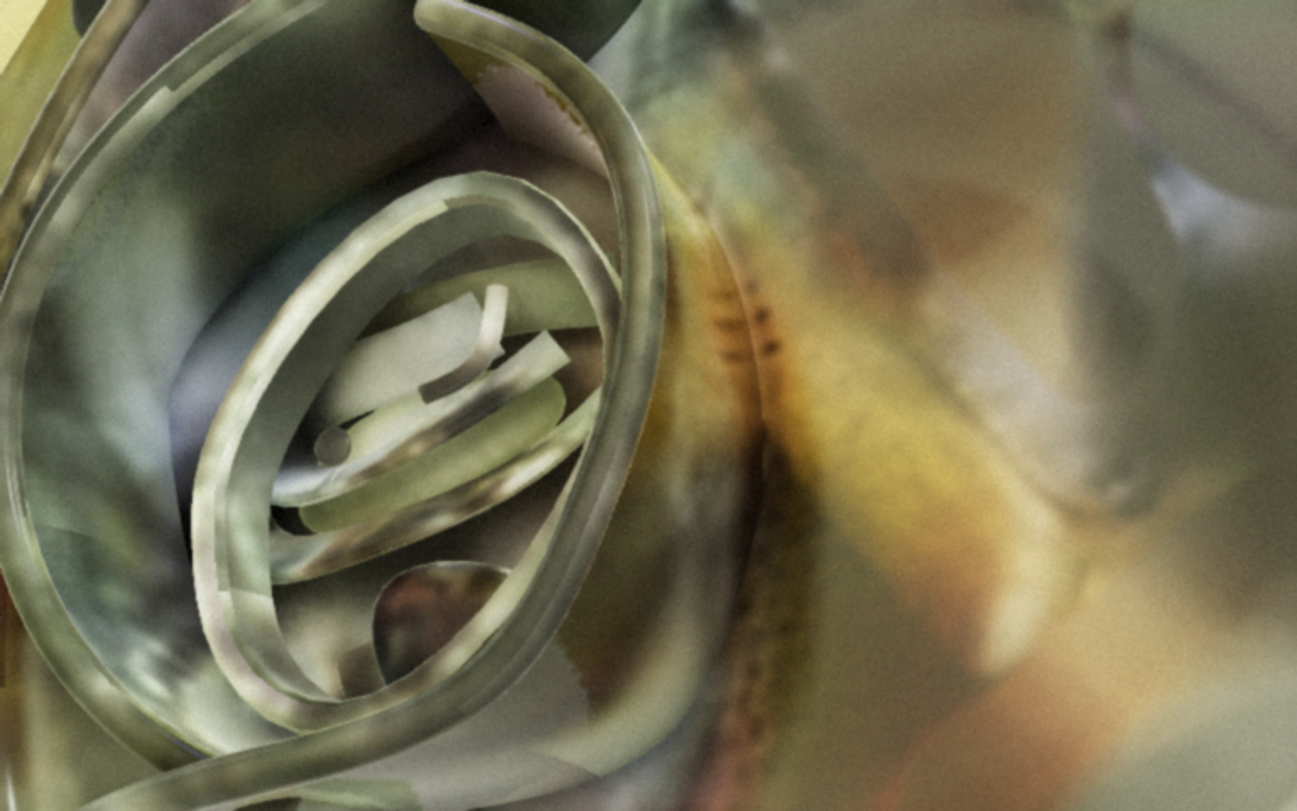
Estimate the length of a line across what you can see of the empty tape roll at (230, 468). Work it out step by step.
Actual span ≈ 7.7 cm
Edges: (263, 716), (530, 183)
Span in pixels = sqrt((530 - 263)^2 + (716 - 183)^2) = 596 px
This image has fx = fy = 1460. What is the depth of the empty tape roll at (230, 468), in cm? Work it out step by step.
Depth = focal length * actual span / span in pixels = 1460 * 7.7 / 596 = 18.9 cm
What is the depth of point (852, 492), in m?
0.198
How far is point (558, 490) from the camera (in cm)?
21.4
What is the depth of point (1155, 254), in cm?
19.2
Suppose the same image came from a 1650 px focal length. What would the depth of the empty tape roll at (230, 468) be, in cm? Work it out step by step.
Depth = focal length * actual span / span in pixels = 1650 * 7.7 / 596 = 21.3 cm
